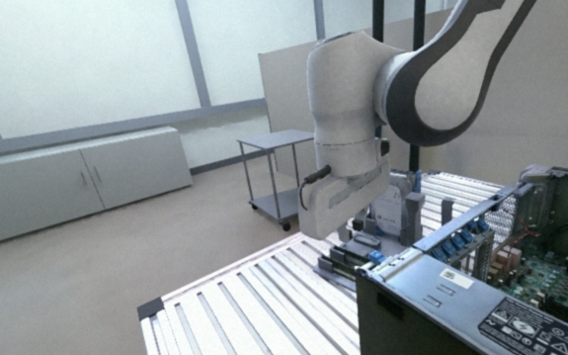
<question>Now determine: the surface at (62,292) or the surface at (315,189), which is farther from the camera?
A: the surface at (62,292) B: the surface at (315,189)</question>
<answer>A: the surface at (62,292)</answer>
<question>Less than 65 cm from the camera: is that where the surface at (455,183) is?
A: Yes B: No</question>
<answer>B: No</answer>
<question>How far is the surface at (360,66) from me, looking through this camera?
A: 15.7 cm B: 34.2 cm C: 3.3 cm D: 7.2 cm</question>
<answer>B: 34.2 cm</answer>
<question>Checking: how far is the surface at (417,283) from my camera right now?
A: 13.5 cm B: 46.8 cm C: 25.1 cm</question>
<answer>C: 25.1 cm</answer>
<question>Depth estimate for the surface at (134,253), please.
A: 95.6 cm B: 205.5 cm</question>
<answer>B: 205.5 cm</answer>
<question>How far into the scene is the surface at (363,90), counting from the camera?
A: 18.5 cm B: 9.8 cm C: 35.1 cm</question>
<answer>C: 35.1 cm</answer>
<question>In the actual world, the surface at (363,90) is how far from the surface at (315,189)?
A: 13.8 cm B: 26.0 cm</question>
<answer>A: 13.8 cm</answer>
